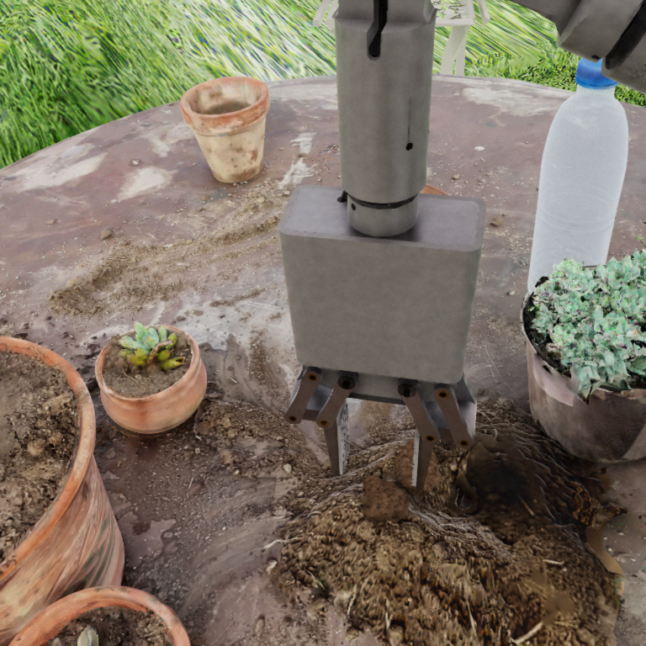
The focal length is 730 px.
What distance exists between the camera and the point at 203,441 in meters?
0.629

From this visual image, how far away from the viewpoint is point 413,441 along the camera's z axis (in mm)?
563

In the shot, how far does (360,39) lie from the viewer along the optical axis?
0.913 ft

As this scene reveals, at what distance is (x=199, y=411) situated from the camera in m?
0.650

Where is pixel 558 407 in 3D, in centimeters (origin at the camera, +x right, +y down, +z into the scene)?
(18.2, 6.5, 56.2)

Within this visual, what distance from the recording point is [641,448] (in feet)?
1.875

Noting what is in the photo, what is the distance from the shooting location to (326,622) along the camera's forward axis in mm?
506

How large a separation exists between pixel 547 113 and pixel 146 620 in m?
0.897

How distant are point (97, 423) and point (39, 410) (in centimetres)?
20.6

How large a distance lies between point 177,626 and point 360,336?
0.192 metres

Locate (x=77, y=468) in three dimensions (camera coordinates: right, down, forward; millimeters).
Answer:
(-141, 84, 420)

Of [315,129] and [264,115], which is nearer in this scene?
[264,115]

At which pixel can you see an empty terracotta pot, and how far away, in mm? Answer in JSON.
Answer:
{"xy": [221, 106], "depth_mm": 950}

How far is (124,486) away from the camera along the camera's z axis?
1.981 feet

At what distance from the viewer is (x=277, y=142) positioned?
1023 mm

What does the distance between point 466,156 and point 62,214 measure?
1.738ft

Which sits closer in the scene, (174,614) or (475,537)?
(174,614)

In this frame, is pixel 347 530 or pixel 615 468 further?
pixel 615 468
